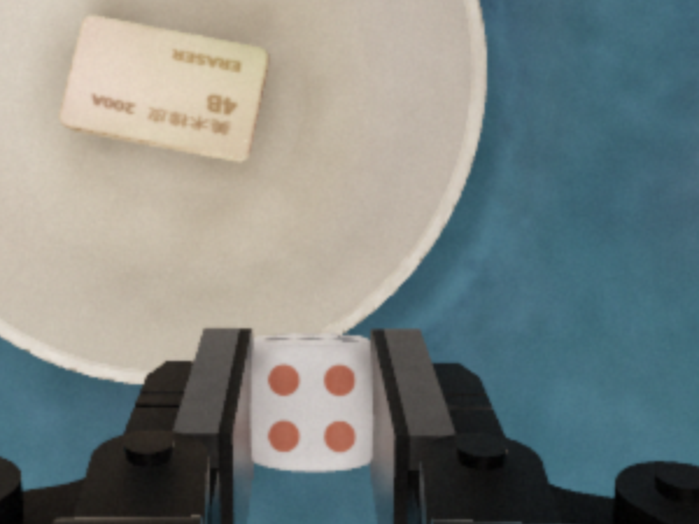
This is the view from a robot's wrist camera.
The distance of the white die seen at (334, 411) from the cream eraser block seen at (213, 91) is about 10.3cm.
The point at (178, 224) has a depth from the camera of 24.5cm.
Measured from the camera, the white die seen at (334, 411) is 15.1cm away.
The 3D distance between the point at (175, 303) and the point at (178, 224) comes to 2.3cm.
